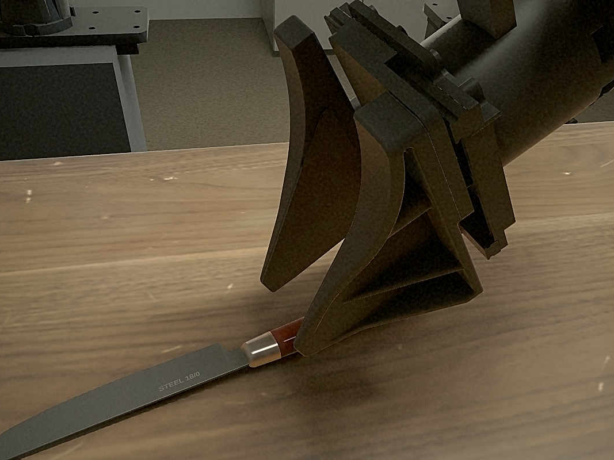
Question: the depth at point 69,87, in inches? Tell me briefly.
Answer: Roughly 19.1 inches from the viewpoint.

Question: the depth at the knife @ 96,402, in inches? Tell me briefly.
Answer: Roughly 9.0 inches from the viewpoint.

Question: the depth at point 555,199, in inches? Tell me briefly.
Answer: Roughly 13.9 inches from the viewpoint.

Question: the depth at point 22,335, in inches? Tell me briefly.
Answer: Roughly 10.1 inches from the viewpoint.

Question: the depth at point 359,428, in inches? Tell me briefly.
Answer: Roughly 9.0 inches from the viewpoint.

